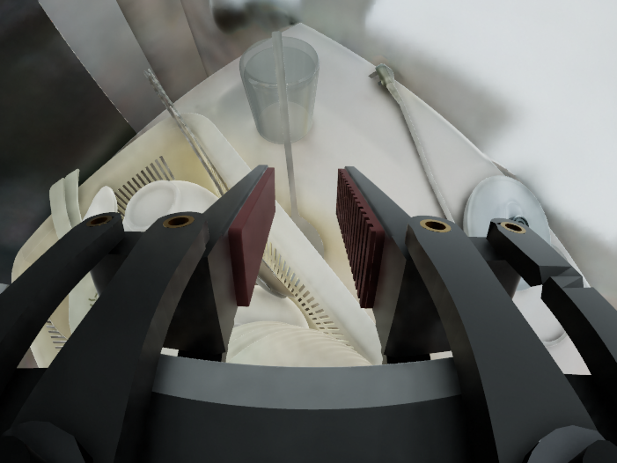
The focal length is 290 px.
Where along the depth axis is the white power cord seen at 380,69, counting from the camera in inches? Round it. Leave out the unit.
14

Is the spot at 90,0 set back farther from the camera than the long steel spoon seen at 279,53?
yep

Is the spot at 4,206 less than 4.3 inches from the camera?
nope

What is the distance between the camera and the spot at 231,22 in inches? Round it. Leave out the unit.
22

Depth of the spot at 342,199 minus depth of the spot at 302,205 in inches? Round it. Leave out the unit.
-8

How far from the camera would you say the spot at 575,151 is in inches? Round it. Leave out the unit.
9

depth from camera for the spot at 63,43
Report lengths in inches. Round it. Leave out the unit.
7

